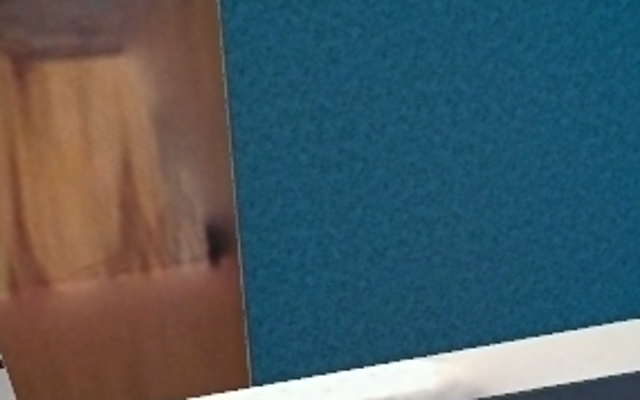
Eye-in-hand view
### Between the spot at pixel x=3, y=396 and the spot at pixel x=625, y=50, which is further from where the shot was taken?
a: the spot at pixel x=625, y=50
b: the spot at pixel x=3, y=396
b

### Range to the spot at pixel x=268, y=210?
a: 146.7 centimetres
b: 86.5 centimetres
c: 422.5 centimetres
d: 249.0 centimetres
b

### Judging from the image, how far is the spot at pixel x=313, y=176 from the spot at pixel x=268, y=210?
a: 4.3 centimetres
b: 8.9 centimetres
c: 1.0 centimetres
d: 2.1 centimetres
a

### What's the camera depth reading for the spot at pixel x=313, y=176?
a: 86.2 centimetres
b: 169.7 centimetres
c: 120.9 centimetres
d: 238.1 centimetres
a

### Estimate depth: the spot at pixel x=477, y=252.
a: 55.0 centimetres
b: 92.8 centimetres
b

